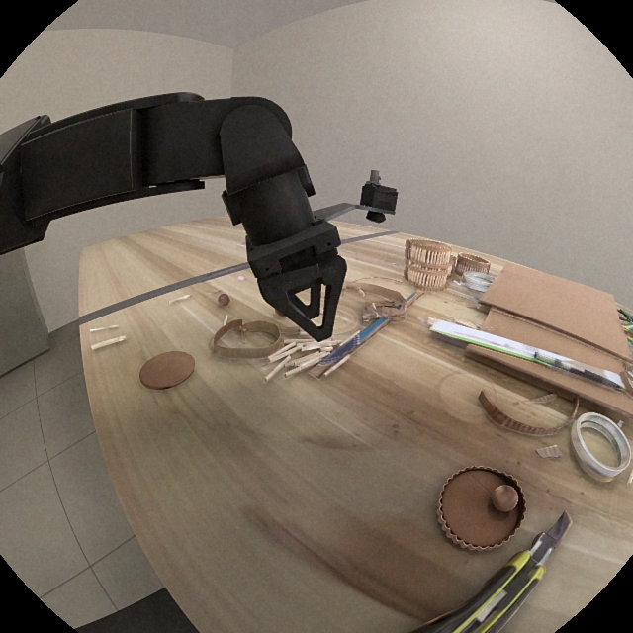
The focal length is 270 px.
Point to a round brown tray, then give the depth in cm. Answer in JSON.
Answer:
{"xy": [467, 507], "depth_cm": 15.2}

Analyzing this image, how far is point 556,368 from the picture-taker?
0.869ft

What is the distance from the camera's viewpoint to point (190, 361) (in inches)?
12.41

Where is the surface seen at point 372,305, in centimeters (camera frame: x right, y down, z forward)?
(9.5, -1.9, 45.9)

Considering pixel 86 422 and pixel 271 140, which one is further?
pixel 86 422

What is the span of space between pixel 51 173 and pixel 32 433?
165.6 cm

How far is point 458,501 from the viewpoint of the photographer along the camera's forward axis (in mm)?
158

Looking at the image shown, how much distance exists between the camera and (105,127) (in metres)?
0.112

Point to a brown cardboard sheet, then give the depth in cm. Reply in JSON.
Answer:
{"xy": [597, 356], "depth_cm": 27.3}

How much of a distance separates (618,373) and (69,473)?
5.625ft

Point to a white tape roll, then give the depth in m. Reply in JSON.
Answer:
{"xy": [576, 433], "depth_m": 0.175}

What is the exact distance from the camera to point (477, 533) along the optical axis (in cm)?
13.1

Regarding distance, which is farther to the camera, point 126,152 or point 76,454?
point 76,454

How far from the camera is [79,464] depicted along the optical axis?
0.748 metres

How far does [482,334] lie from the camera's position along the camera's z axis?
0.351 m

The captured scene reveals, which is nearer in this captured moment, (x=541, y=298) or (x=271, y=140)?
(x=271, y=140)

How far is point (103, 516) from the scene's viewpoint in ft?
1.931

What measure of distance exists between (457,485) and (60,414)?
1.744 meters

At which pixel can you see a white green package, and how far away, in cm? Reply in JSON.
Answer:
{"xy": [476, 340], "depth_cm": 33.8}

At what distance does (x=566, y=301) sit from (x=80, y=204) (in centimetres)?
80.2

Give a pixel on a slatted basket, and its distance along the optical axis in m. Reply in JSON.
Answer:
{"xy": [423, 260], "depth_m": 0.529}

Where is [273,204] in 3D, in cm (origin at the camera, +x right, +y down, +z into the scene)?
(-3.0, -7.8, 17.8)
